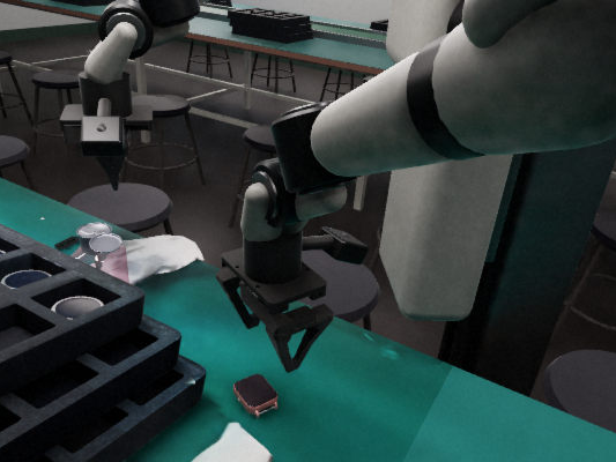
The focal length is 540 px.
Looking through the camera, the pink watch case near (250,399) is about 599 millimetres away.
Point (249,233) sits 484 millimetres from the camera.
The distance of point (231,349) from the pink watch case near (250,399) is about 103 millimetres.
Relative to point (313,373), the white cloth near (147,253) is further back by 208 millimetres.
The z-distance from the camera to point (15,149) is 1997 millimetres.
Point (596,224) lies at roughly 1795 millimetres from the camera.
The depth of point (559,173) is 612 millimetres.
